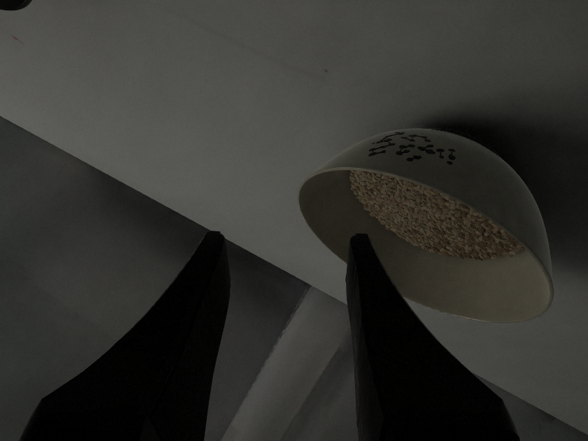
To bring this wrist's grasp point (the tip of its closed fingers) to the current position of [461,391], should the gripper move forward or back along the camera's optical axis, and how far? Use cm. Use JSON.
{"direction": "back", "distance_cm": 6.2}

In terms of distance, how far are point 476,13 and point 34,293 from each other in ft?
2.287

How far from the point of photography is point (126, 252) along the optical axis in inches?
25.78

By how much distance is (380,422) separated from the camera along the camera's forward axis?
0.080m

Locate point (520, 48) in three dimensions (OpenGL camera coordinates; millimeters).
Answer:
(82, 63, -152)

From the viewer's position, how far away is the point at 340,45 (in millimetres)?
197

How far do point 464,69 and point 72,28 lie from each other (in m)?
0.295

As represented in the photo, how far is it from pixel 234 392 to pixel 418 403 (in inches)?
21.31

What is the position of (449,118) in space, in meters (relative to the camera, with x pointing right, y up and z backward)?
(0.073, 0.048, -0.198)

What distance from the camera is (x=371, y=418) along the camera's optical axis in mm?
90

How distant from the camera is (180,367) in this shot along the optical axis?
0.311 feet

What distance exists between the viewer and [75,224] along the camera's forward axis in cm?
67.8

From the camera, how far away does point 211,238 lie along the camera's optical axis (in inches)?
5.34

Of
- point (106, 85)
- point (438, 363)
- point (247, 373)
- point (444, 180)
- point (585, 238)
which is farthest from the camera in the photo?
point (247, 373)

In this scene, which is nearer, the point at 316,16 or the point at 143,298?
the point at 316,16

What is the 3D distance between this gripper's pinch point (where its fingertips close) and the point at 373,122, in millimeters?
119

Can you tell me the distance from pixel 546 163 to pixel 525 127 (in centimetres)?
2.3

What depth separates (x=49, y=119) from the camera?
0.583 meters

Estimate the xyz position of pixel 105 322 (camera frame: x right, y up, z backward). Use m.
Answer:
(-0.274, -0.147, -0.621)

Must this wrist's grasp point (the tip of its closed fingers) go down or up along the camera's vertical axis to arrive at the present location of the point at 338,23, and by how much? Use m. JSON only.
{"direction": "up", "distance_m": 0.102}

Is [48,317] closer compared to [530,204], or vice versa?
[530,204]

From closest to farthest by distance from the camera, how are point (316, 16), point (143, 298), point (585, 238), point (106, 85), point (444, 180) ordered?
point (444, 180) → point (316, 16) → point (585, 238) → point (106, 85) → point (143, 298)

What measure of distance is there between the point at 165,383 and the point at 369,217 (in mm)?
191

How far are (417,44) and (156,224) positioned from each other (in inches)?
22.27

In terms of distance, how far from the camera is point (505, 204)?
154 millimetres

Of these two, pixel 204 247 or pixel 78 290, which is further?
pixel 78 290

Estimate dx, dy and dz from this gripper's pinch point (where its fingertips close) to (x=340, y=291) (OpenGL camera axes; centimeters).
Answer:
(6.1, -7.5, -39.2)
